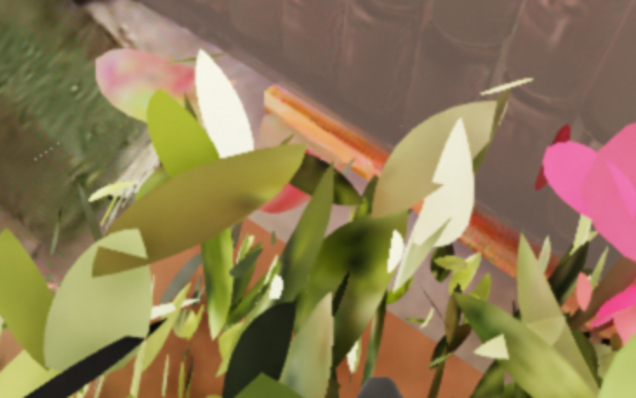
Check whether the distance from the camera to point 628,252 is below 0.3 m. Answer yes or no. Yes
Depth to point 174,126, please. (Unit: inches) The depth is 7.5 in.
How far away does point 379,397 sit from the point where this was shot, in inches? Roughly 3.9 in from the viewpoint.
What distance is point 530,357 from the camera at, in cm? About 14.7 cm.
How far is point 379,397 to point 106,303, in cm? approx 8.6 cm
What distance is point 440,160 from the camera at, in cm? About 15.2 cm.
